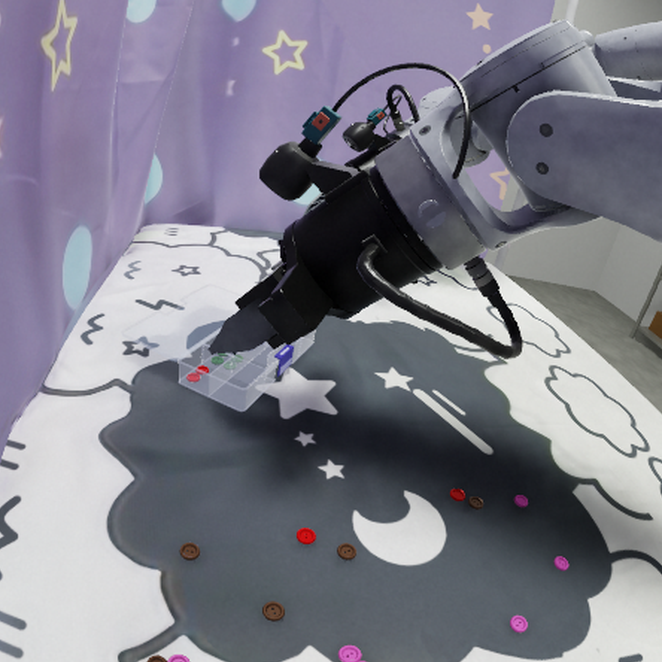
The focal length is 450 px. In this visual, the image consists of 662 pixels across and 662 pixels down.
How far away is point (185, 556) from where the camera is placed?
210 mm

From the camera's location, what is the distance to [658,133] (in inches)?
5.43

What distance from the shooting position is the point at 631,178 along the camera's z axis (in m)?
0.155

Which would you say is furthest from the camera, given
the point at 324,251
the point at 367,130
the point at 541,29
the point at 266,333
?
the point at 367,130

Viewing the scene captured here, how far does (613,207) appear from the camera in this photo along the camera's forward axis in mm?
169

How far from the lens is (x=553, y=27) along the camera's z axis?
0.156 meters

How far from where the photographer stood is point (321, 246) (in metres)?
0.235

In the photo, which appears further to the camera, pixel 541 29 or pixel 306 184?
pixel 306 184

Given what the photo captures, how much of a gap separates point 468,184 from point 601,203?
6.2 cm

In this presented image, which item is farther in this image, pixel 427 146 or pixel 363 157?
pixel 363 157

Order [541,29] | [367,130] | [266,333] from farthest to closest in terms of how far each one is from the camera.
[367,130] > [266,333] > [541,29]

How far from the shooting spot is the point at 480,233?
206mm

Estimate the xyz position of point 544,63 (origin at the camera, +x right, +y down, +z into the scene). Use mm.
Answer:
(93, -122, 162)

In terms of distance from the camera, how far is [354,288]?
0.241 m

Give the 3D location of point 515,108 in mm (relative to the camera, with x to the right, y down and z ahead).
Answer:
(83, -104, 179)

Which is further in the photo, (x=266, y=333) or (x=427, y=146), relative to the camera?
(x=266, y=333)

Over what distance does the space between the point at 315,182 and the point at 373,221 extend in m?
0.044

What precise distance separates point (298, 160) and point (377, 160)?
0.144 ft

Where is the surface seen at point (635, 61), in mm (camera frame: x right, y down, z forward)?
(437, -409, 475)

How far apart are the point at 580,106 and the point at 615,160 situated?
27 millimetres

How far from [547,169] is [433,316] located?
0.085m

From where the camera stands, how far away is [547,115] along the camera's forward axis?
161mm

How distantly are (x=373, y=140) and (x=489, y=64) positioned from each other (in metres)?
0.318
